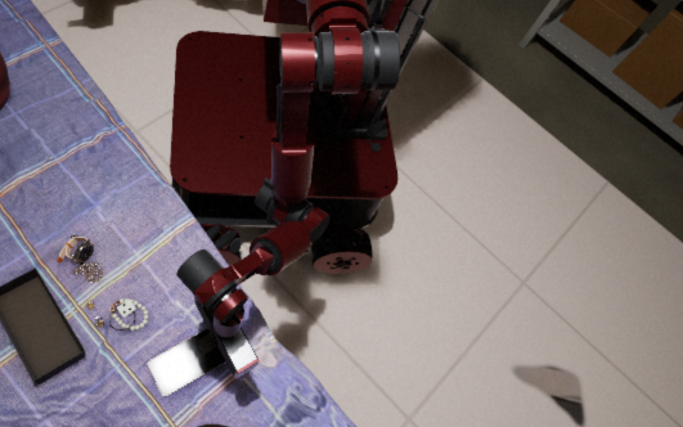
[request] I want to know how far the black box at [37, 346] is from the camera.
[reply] 3.5 ft
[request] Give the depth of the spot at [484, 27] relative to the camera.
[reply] 8.0 ft
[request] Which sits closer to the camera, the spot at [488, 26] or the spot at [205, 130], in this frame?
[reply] the spot at [205, 130]
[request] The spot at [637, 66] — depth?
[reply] 7.3 ft
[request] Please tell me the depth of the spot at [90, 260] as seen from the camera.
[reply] 3.8 ft
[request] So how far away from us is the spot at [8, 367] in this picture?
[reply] 3.4 ft
